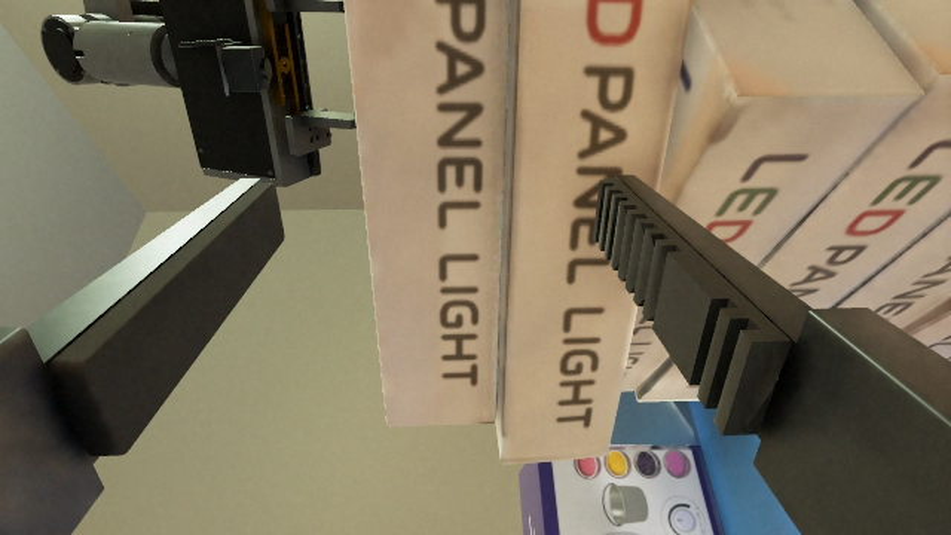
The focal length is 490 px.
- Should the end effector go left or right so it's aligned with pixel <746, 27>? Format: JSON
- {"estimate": "right"}
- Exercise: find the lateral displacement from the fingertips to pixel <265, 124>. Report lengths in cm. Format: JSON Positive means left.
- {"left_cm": 12.2}
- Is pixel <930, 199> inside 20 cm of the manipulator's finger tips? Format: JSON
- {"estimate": true}
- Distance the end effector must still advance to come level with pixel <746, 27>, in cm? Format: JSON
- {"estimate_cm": 1.6}
